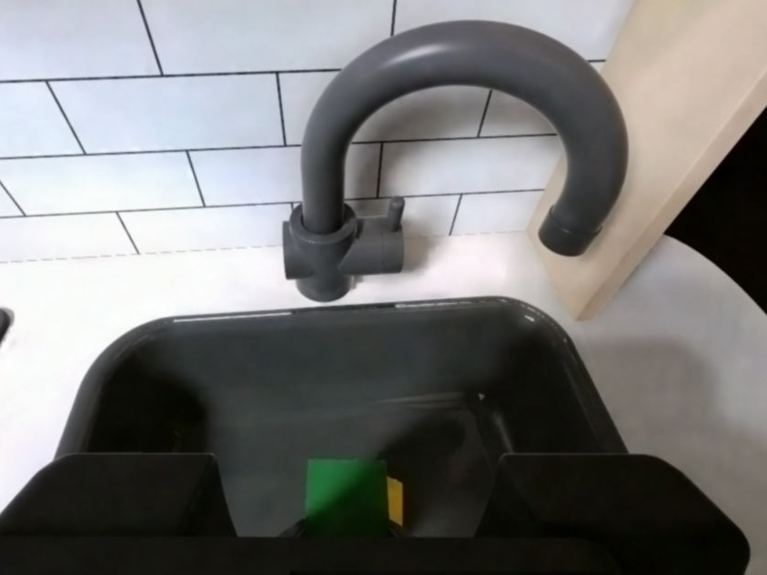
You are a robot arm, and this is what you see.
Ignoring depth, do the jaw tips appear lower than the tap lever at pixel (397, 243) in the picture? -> Yes.
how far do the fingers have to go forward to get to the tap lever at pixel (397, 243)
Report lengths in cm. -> Around 9.6 centimeters to go.
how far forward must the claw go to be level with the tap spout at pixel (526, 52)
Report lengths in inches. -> I'd say 1.2 inches.
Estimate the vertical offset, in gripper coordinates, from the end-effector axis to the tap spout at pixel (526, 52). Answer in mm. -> It's 152 millimeters up.
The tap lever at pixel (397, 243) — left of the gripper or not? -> No.
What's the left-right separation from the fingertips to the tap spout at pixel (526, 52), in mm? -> Should be 55 millimeters to the right.
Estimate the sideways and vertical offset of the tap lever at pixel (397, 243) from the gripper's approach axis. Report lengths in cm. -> Go 2.8 centimeters to the right and 7.6 centimeters up.
